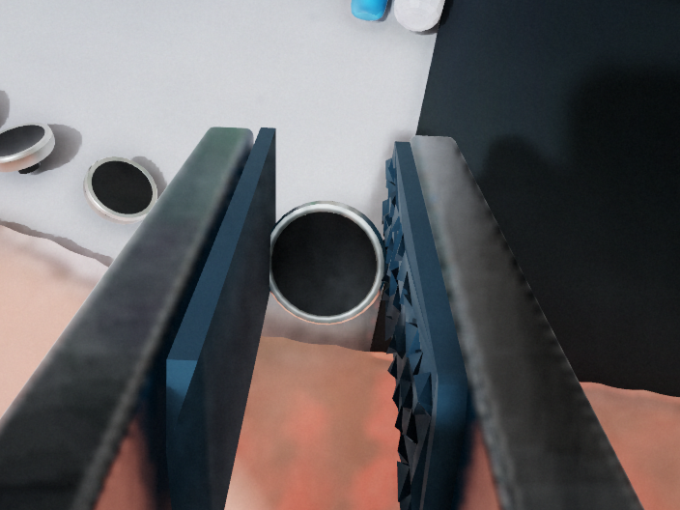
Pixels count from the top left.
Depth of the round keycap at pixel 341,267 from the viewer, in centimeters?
About 9.0cm.
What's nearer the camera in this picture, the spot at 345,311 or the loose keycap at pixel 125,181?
The closer one is the spot at 345,311.
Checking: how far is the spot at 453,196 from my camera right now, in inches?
Approximately 2.9in.
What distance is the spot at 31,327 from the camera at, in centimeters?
Estimated at 14.8cm.
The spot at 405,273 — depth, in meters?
Roughly 0.066m.
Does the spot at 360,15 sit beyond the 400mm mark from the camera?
Nope
